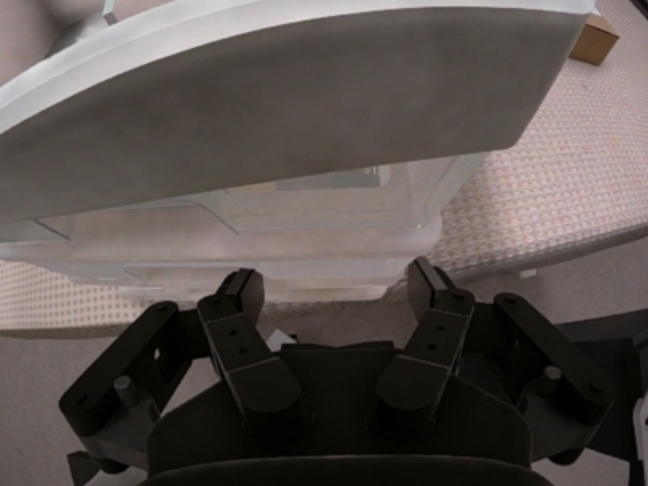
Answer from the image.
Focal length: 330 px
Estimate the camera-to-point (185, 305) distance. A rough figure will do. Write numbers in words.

twenty-three centimetres

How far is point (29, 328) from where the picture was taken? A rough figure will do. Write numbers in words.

twenty-three centimetres

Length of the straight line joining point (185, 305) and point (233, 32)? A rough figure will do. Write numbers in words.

twenty-four centimetres

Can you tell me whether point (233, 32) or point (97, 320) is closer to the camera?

point (233, 32)

